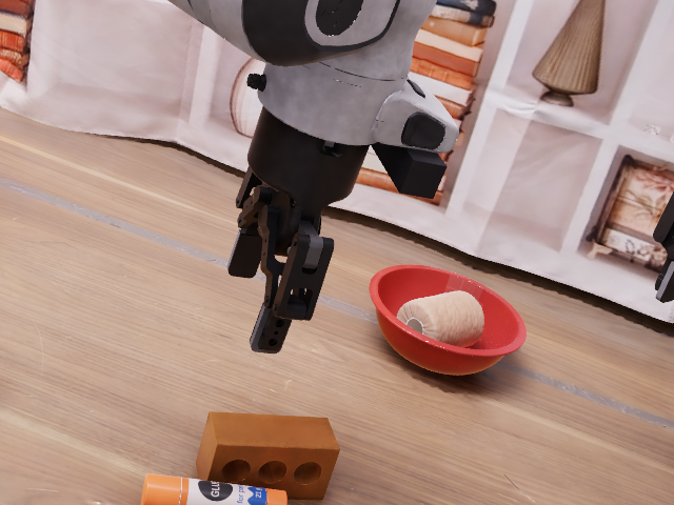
closer to viewer pixel 218,422 vs pixel 96,12 - pixel 218,422
pixel 39,221 camera distance - 42.6 inches
camera range to pixel 80,7 - 48.5 inches
real distance pixel 588,446 to pixel 96,12 - 29.7 inches
